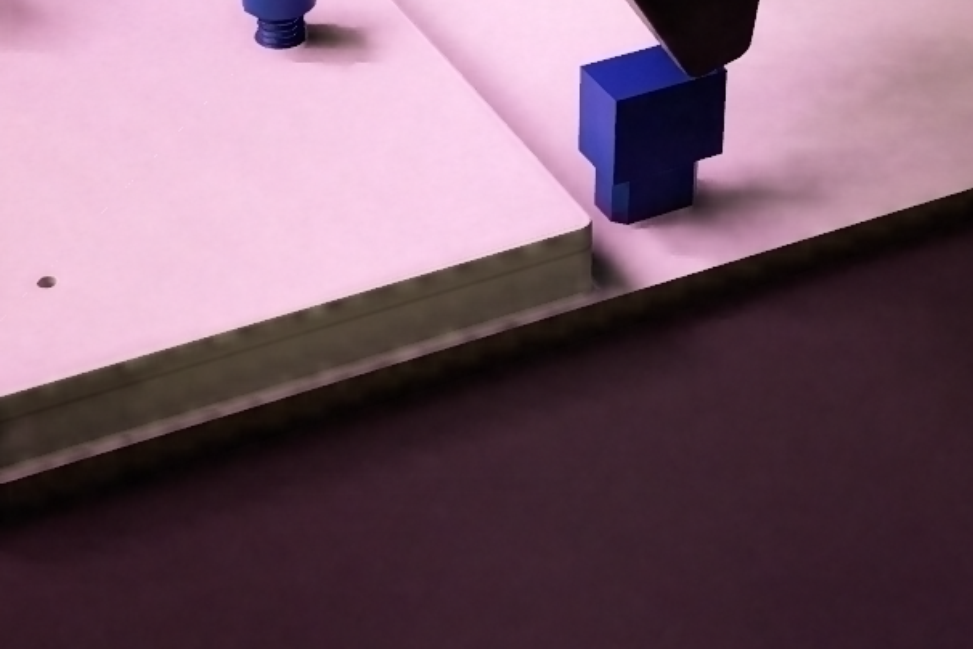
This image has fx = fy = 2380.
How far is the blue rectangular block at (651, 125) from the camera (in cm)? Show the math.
Physical size ≈ 2.9 cm
Opposite edges: (649, 218), (654, 46)
Size in pixels = √((654 - 649)² + (218 - 46)²) = 172 px
Depth = focal length · physical size / size in pixels = 2380 · 2.9 / 172 = 40.1 cm
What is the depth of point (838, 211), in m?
0.40
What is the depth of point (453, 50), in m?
0.44
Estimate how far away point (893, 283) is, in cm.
39.5
